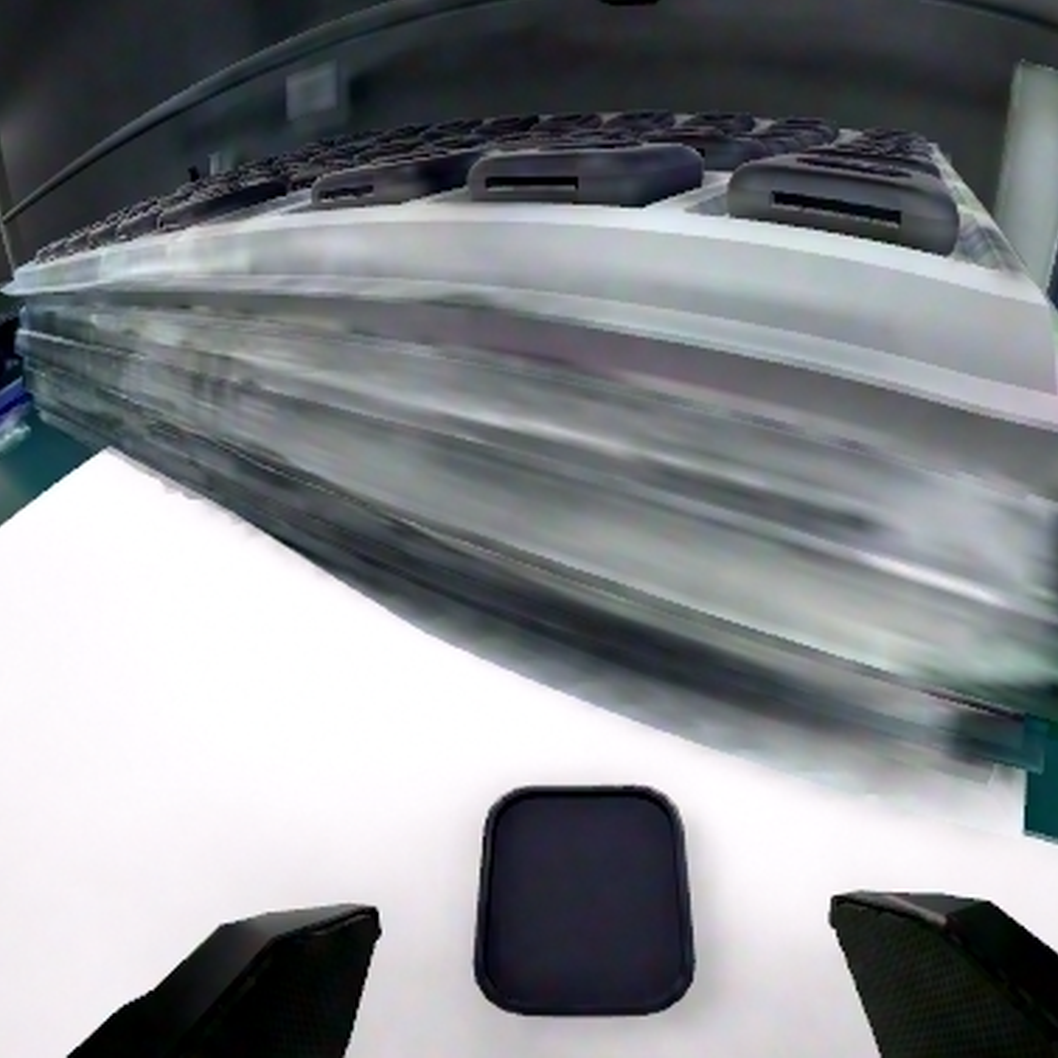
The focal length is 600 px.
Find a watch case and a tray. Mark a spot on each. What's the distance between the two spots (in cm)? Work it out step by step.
Watch case: at (630, 938), depth ≈ 9.2 cm
Tray: at (644, 520), depth ≈ 9.9 cm
Difference across the image ≈ 7.8 cm
Depth difference = 9.9 - 9.2 = 0.7 cm
Total distance = sqrt(difference across the image^2 + depth difference^2) = sqrt(7.8^2 + 0.7^2) = 7.8 cm
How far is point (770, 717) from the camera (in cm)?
13.6
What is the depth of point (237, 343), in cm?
14.3
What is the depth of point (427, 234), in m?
0.101
